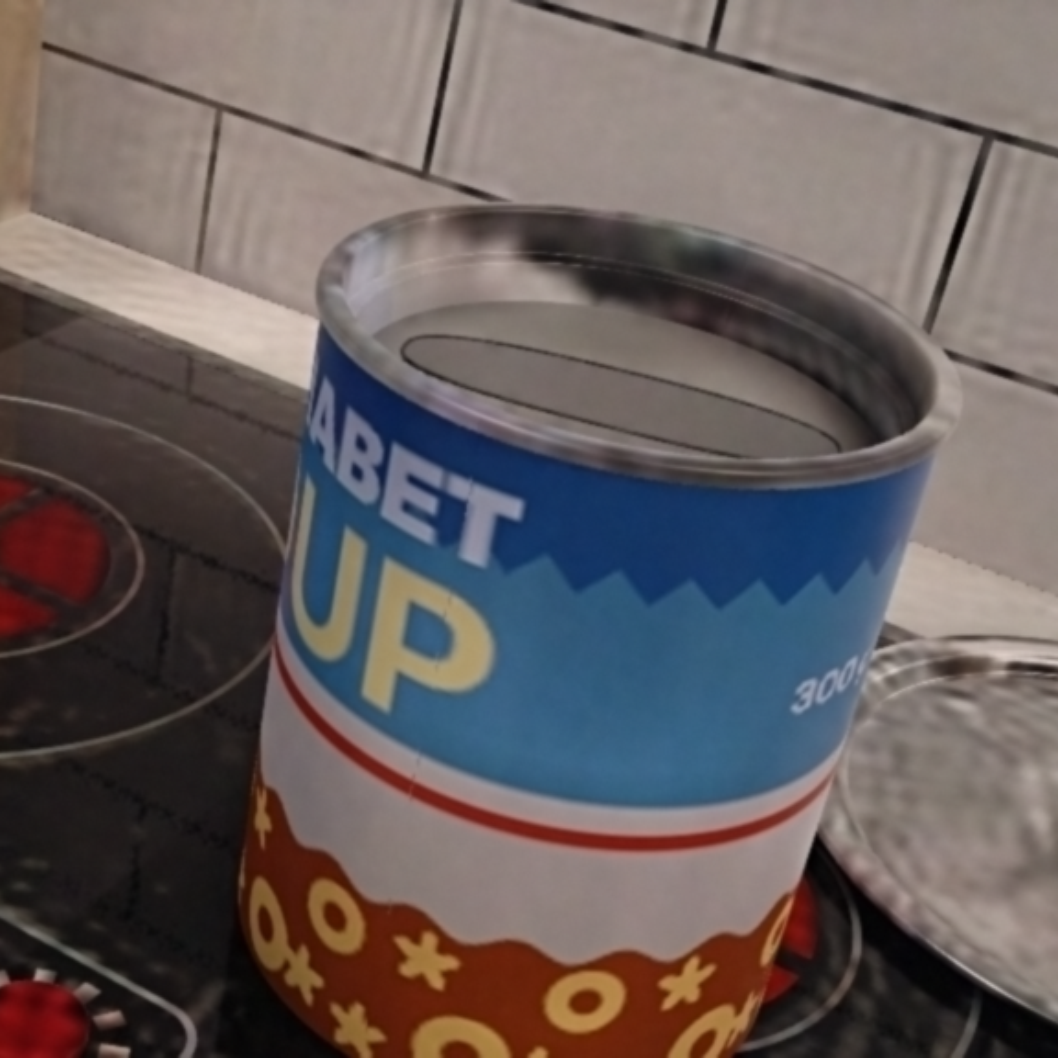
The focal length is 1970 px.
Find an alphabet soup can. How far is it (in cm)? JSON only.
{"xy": [546, 467], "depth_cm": 17.6}
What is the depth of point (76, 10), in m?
0.409
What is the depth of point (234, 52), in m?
0.392
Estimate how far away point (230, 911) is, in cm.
23.4
